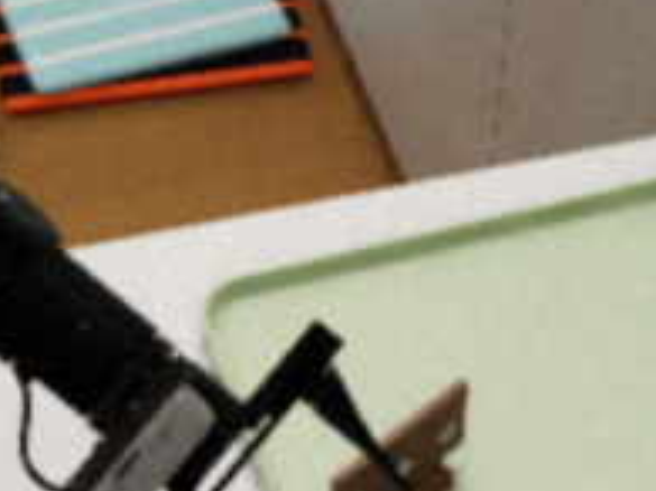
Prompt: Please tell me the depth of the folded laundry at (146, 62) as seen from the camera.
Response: I'd say 9.4 ft.

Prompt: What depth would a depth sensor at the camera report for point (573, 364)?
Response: It's 5.4 ft away.

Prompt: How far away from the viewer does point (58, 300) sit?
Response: Depth: 4.2 ft.

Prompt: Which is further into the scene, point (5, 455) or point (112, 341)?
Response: The more distant is point (5, 455).

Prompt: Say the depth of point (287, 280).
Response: Maybe 5.5 ft.

